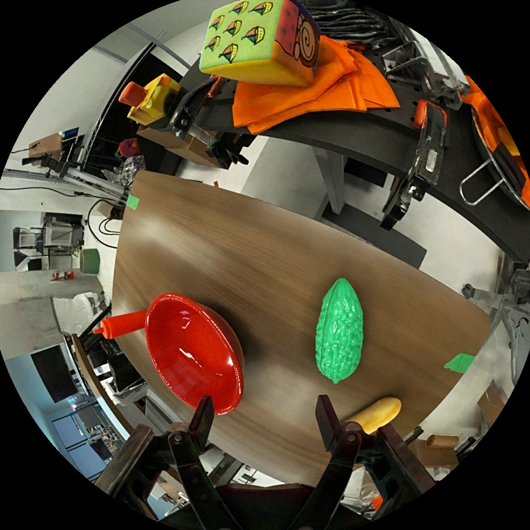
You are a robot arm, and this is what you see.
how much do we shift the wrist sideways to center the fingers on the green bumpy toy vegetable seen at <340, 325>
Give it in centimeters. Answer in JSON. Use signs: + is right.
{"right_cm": 5.8}
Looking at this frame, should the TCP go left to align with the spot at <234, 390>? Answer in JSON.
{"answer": true}
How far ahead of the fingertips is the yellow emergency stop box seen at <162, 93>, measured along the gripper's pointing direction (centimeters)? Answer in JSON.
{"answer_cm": 8.3}
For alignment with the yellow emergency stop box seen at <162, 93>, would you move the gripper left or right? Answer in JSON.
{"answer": "left"}
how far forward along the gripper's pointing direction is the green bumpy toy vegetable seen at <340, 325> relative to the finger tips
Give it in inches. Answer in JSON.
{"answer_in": 0.9}
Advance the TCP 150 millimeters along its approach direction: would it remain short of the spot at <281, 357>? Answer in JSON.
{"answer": false}
